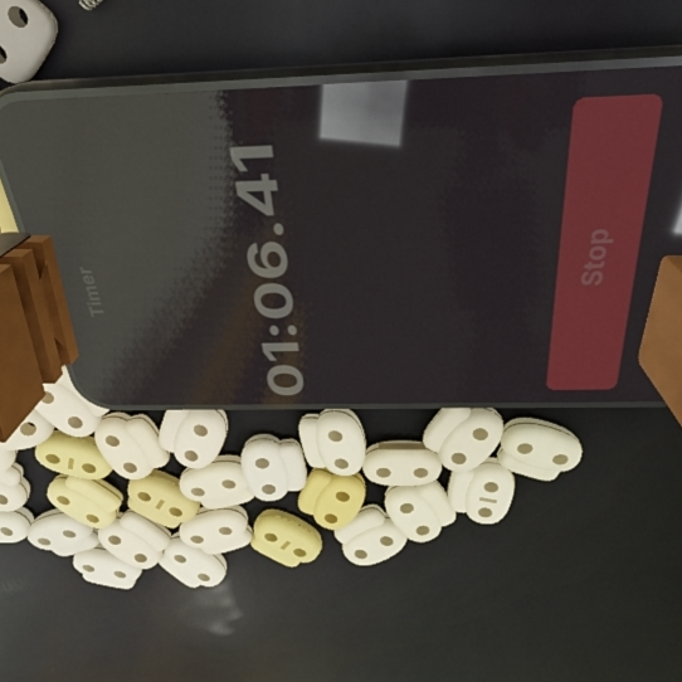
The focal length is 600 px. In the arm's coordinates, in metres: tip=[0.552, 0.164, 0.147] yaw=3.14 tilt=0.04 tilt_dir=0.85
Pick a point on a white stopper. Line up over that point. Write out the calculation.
White stopper: at (330, 448)
Spot straight below the gripper: (373, 176)
Offset right in the image ≈ -0.010 m
Offset up in the image ≈ -0.071 m
Image right, in the arm's axes = (cos(yaw), sin(yaw)) = (cos(3.14), sin(3.14)) = (-1.000, 0.002)
Image up, in the arm's axes = (-sin(yaw), cos(yaw)) = (-0.002, -1.000)
Move = offset right * image right + offset up * image up = -0.010 * (-1.000, 0.002) + (-0.071) * (-0.002, -1.000) = (0.010, 0.071) m
New position = tip + move = (0.552, 0.164) + (0.010, 0.071) = (0.562, 0.235) m
Distance to move = sqrt(0.010^2 + 0.071^2) = 0.072 m
Lined up before the move (within 0.02 m)? 0.072 >= 0.02, so no
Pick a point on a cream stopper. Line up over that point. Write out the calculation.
Cream stopper: at (141, 551)
Spot straight below the gripper: (373, 176)
Offset right in the image ≈ -0.065 m
Offset up in the image ≈ -0.112 m
Image right, in the arm's axes = (cos(yaw), sin(yaw)) = (cos(3.14), sin(3.14)) = (-1.000, 0.002)
Image up, in the arm's axes = (-sin(yaw), cos(yaw)) = (-0.002, -1.000)
Move = offset right * image right + offset up * image up = -0.065 * (-1.000, 0.002) + (-0.112) * (-0.002, -1.000) = (0.065, 0.112) m
New position = tip + move = (0.552, 0.164) + (0.065, 0.112) = (0.617, 0.276) m
Distance to move = sqrt(0.065^2 + 0.112^2) = 0.129 m
Lined up before the move (within 0.02 m)? 0.129 >= 0.02, so no
